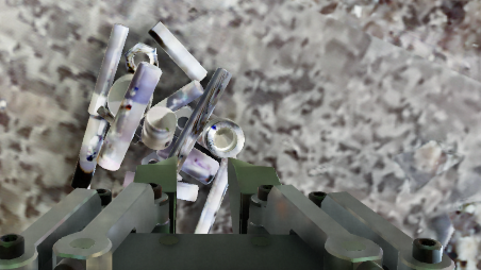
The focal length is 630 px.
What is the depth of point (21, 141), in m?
0.27
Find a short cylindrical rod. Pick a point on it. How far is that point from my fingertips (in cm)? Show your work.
Where the fingertips would meet: pixel (202, 160), depth ≈ 23.3 cm
Short cylindrical rod: pixel (145, 81), depth ≈ 24.6 cm
Ahead = object depth − fingertip depth = 24.6 − 23.3 = 1.3 cm
Right of the fingertips ≈ -2.2 cm
Down from the fingertips ≈ -2.9 cm
Distance = √(ahead² + right² + down²) = √(1.3² + (-2.2)² + (-2.9)²) = 3.9 cm
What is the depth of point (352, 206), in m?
0.14
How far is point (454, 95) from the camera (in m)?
0.27
